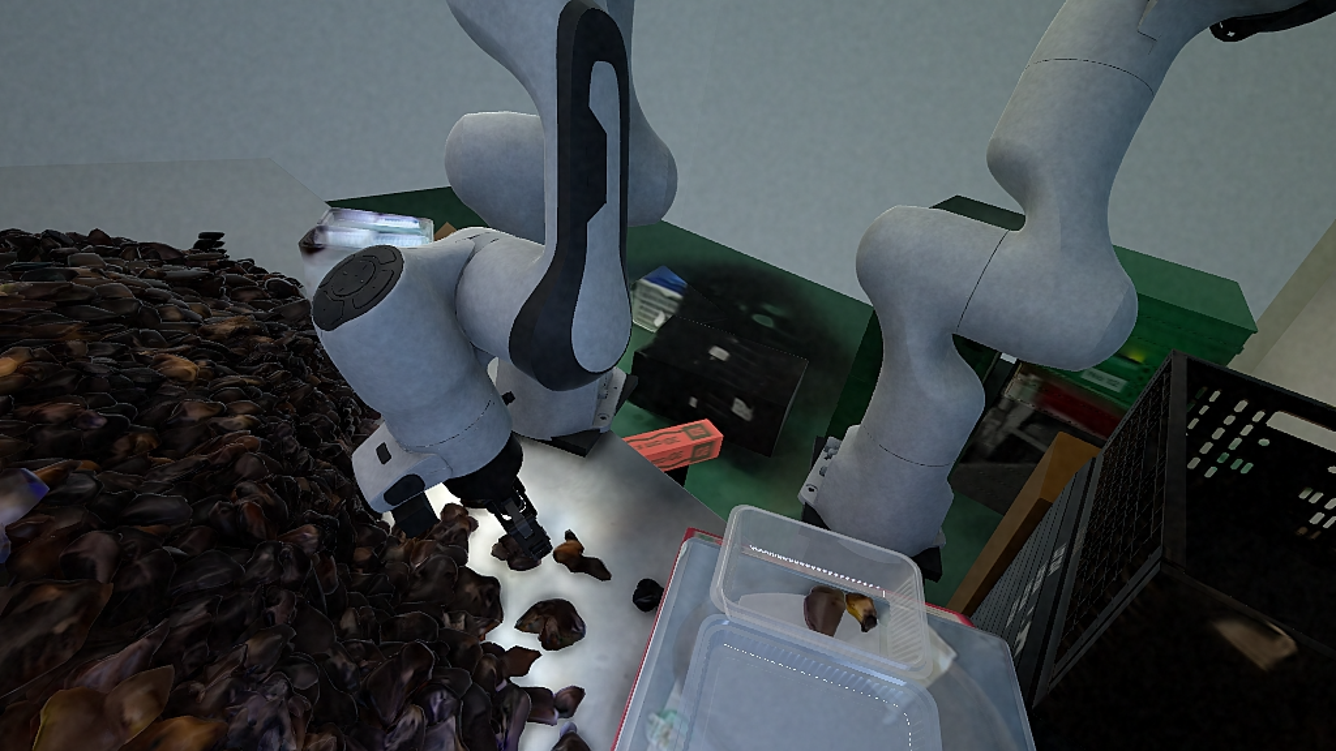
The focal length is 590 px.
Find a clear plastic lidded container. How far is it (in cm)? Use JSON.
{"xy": [775, 681], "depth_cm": 43.1}
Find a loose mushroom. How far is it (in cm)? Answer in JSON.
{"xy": [576, 558], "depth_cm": 63.8}
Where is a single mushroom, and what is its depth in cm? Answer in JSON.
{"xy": [28, 639], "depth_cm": 32.6}
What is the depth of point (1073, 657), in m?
0.55
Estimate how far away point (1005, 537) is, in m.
1.23
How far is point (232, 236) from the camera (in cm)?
116.7
